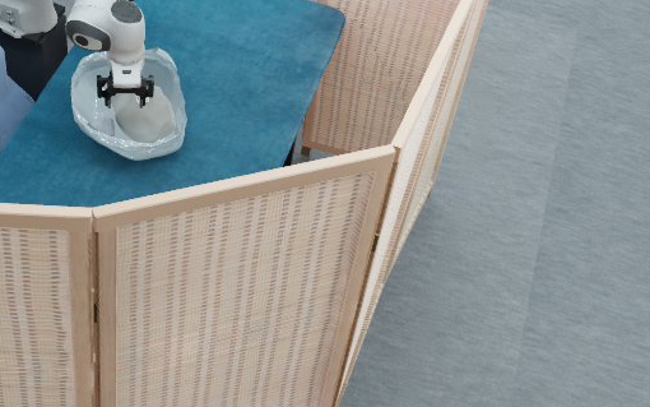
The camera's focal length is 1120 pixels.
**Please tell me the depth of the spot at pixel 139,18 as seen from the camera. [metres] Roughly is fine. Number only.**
2.6

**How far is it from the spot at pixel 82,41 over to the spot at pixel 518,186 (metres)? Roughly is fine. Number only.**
2.0

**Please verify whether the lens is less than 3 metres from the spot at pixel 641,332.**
no

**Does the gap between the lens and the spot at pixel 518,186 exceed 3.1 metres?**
yes

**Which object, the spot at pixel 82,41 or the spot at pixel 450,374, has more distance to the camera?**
spot at pixel 450,374

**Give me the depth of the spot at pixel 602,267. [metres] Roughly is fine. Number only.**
3.9

